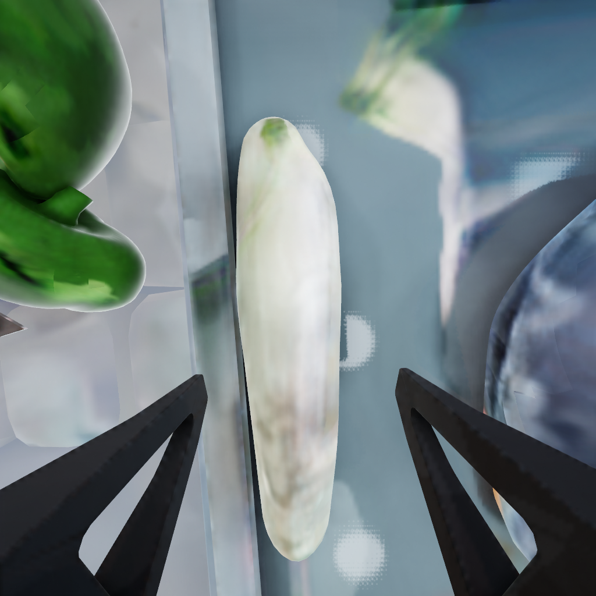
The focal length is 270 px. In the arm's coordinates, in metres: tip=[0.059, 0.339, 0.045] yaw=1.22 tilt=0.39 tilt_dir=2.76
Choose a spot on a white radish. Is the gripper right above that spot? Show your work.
White radish: at (271, 249)
Where the gripper would land: (299, 362)
Gap right in the picture ≈ -0.014 m
Gap up in the picture ≈ 0.059 m
Picture right, in the arm's axes = (cos(yaw), sin(yaw)) = (cos(1.22), sin(1.22)) = (0.344, 0.939)
Picture up, in the arm's axes = (-sin(yaw), cos(yaw)) = (-0.939, 0.344)
Move = gap right × picture right + gap up × picture up = -0.014 × (0.344, 0.939) + 0.059 × (-0.939, 0.344) = (-0.060, 0.007) m
Goal = tip + move = (0.059, 0.339) + (-0.060, 0.007) = (-0.001, 0.346) m
Distance to move = √((-0.060)² + 0.007²) = 0.060 m
Lined up (within 0.02 m)? 0.060 ≥ 0.02, so no
